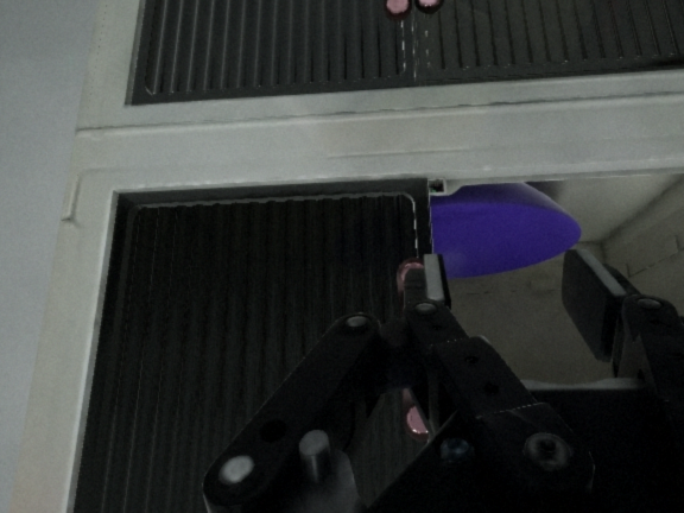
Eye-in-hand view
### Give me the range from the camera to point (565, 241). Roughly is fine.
From the viewpoint of this photo, point (565, 241) is 0.36 m away.

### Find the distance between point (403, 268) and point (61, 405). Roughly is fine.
In the real scene, point (403, 268) and point (61, 405) are separated by 0.20 m, point to point.

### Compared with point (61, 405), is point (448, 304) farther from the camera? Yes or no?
no

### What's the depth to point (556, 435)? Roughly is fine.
Looking through the camera, point (556, 435) is about 0.07 m away.

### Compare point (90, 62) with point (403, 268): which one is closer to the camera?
For point (90, 62) versus point (403, 268), closer to the camera is point (403, 268).

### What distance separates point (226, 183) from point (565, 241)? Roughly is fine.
As the crow flies, point (226, 183) to point (565, 241) is 0.27 m.

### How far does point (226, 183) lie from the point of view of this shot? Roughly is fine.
In this image, the depth of point (226, 183) is roughly 0.29 m.

